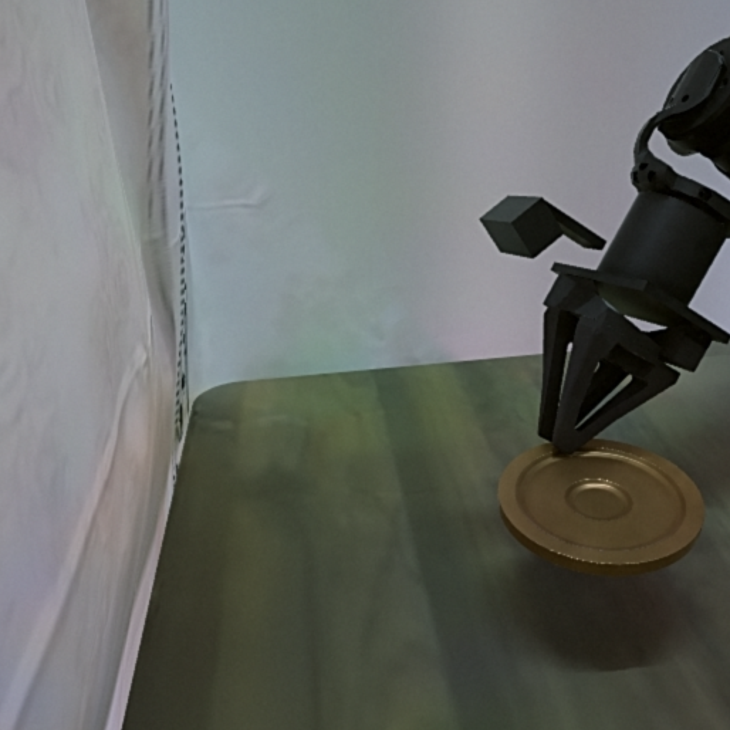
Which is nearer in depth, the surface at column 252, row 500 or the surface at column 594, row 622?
It's the surface at column 594, row 622.

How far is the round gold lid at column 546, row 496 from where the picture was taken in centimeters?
46.0 centimeters from the camera.

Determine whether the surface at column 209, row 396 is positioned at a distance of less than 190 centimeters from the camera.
yep

